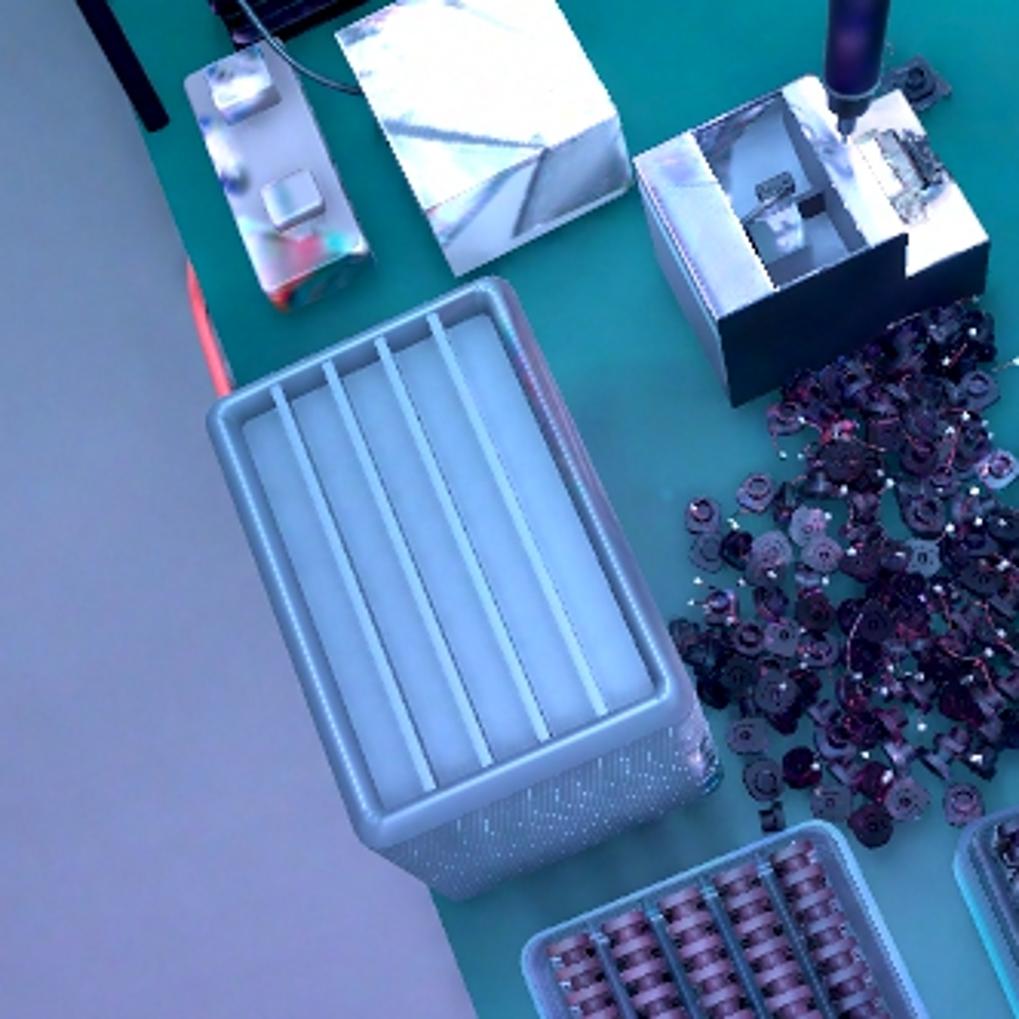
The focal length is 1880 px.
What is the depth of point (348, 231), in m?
1.32
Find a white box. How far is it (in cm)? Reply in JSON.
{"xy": [507, 151], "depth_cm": 123.3}
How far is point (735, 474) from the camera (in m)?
1.24
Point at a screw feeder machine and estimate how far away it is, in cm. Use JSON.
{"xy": [867, 213], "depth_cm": 111.9}
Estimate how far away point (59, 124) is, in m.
2.37
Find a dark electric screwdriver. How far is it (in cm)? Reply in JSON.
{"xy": [857, 87], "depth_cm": 107.3}
